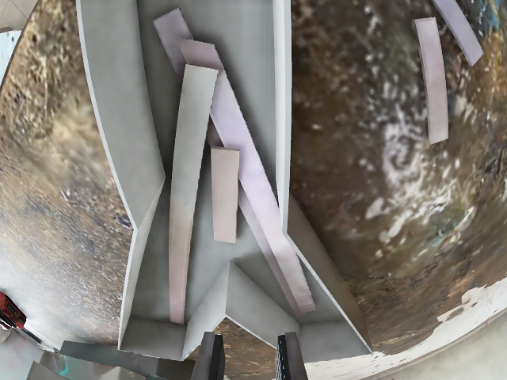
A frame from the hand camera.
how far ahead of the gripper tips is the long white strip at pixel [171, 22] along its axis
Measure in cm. 5
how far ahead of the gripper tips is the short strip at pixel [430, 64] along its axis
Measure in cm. 6
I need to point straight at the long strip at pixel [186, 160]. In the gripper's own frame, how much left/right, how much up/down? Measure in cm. 4 to the left and 7 up
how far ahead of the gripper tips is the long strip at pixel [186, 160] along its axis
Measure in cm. 7
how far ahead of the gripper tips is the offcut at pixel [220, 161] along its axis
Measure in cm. 7
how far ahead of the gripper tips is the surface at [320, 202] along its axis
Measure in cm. 9
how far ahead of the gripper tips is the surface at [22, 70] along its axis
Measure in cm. 6
